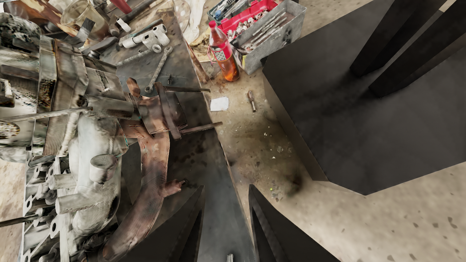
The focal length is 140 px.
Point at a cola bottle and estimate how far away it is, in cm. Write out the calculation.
Pixel: (225, 56)
Opposite edges: (210, 21), (233, 80)
Apparent size = sqrt((233 - 210)^2 + (80 - 21)^2) = 63 px
Actual size: about 33.0 cm
Depth = focal length * actual size / apparent size = 140 * 33.0 / 63 = 73.3 cm
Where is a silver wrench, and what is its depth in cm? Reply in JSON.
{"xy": [152, 81], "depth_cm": 35.3}
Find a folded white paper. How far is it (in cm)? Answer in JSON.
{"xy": [220, 104], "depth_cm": 87.8}
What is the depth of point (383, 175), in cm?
38.2
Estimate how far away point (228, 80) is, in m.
0.906
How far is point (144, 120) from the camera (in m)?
0.194
